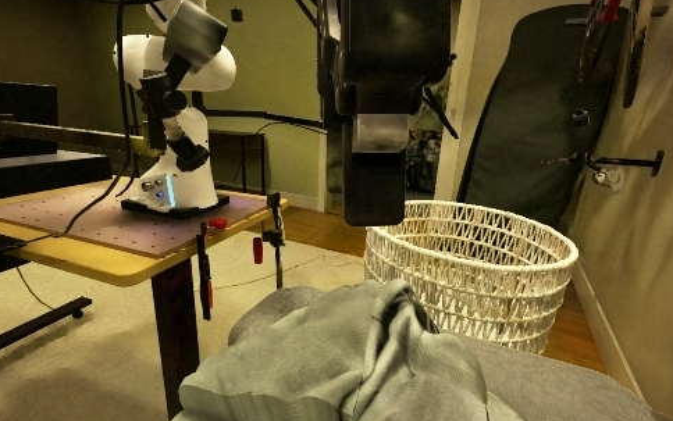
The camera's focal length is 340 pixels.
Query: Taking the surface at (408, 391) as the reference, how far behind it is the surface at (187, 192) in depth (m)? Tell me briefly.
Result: By about 0.502 m.
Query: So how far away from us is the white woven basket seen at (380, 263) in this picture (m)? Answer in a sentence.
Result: It's roughly 0.832 m from the lens.
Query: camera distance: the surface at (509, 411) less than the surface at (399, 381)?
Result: nope
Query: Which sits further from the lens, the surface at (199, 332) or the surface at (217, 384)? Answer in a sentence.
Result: It would be the surface at (199, 332).
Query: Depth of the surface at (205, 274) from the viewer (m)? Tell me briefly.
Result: About 0.723 m from the camera.
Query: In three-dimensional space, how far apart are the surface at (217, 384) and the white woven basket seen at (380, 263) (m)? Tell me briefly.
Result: Somewhere around 0.513 m.
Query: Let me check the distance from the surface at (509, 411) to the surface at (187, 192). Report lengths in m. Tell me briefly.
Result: 0.758 m
